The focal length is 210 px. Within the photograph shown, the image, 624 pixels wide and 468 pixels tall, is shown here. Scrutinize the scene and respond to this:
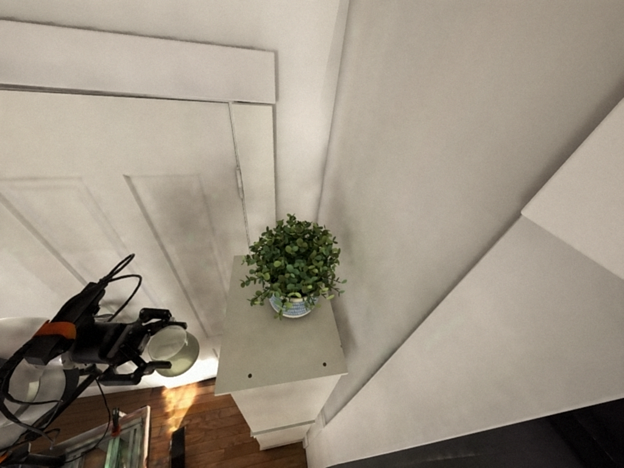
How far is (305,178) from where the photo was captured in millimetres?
781

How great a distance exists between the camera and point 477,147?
219mm

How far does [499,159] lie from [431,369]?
269 millimetres

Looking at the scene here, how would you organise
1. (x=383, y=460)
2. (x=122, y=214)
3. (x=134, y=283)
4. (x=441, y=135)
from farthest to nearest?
(x=383, y=460)
(x=134, y=283)
(x=122, y=214)
(x=441, y=135)

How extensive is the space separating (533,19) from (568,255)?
0.619ft

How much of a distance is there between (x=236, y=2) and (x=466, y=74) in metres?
0.539

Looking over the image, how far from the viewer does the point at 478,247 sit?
0.223 meters

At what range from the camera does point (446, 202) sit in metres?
0.260

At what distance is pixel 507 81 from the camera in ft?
0.623

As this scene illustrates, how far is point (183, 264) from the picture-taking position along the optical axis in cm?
92.3

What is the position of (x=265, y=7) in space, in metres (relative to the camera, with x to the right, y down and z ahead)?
(-0.107, -0.519, 0.484)

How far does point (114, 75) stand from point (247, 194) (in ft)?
1.359

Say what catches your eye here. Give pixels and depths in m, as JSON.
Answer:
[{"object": "stemless glass", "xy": [178, 342], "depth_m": 0.511}, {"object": "potted plant", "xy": [298, 284], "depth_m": 0.449}]

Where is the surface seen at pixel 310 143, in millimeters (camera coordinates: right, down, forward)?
(-5, -300, 702)

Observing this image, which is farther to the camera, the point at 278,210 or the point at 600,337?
the point at 278,210

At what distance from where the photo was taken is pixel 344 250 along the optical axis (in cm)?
60.8

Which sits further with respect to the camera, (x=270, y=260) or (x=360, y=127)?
(x=270, y=260)

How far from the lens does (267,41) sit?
521mm
